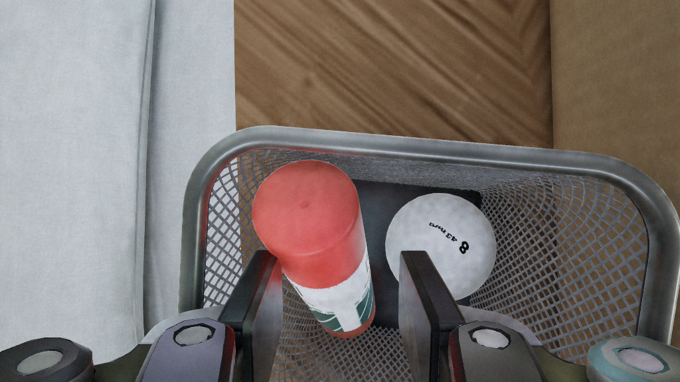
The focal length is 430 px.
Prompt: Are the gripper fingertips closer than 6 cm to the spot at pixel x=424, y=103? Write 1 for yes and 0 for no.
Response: 0

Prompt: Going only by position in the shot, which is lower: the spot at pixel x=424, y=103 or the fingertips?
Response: The fingertips

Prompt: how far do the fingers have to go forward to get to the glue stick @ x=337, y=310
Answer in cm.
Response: 2.5 cm

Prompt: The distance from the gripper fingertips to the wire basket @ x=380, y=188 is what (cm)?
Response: 8.8 cm

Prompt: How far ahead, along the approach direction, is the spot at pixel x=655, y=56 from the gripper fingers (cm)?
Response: 1.3 cm

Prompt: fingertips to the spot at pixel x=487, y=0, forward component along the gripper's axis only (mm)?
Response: 93 mm

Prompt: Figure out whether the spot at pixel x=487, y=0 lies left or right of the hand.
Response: Right

